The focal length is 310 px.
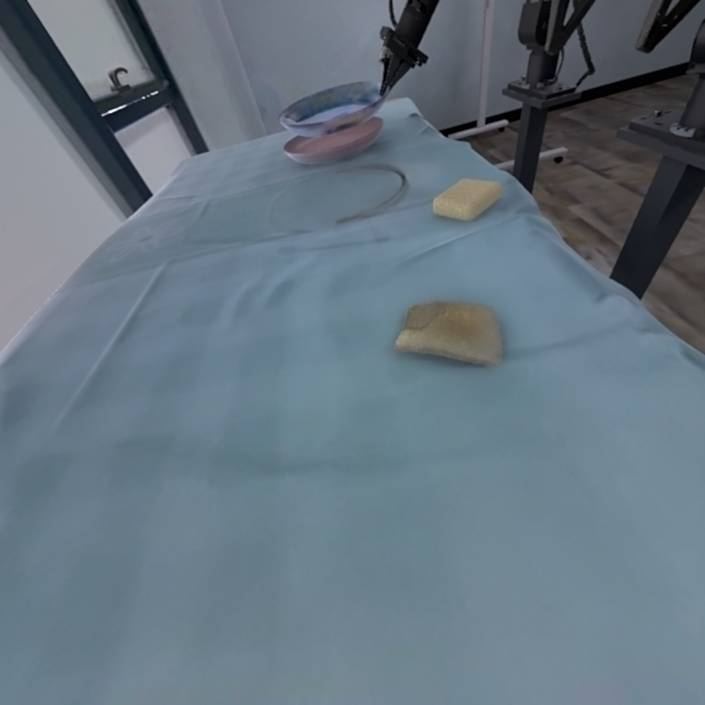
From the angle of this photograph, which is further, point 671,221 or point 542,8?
point 542,8

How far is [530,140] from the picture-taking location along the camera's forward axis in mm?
807

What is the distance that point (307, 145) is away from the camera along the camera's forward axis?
2.743ft

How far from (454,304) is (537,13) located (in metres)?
0.78

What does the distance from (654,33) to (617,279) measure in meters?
0.48

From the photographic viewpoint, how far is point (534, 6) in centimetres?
63.8

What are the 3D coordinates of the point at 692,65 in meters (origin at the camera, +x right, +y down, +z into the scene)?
(0.426, -0.359, 0.393)

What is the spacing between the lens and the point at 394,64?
653mm

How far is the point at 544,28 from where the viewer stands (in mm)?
643

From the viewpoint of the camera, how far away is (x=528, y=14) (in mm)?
657

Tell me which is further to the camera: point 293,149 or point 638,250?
point 293,149

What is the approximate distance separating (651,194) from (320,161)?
61.3 cm

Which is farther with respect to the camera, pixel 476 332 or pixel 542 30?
pixel 542 30

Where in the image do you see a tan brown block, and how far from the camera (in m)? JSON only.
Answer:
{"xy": [479, 330], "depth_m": 0.268}

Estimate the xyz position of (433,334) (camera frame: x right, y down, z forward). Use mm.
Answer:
(69, -15, 267)

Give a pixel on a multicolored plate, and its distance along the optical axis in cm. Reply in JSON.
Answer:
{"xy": [340, 102], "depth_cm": 78.4}

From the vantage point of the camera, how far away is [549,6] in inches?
24.69

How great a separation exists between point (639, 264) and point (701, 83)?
0.25 m

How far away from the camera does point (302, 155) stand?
2.306ft
